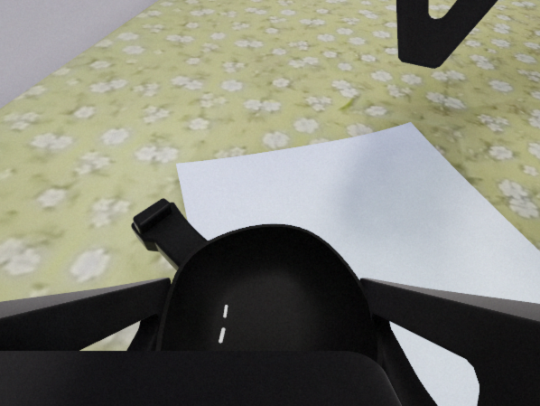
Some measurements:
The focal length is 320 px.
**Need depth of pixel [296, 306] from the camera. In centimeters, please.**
12.2 centimeters

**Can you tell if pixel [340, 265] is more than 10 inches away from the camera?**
no

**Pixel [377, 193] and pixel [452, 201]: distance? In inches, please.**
2.1 inches

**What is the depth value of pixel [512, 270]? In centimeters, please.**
19.7 centimeters

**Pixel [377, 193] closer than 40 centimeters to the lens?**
yes

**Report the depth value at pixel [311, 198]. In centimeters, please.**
23.3 centimeters

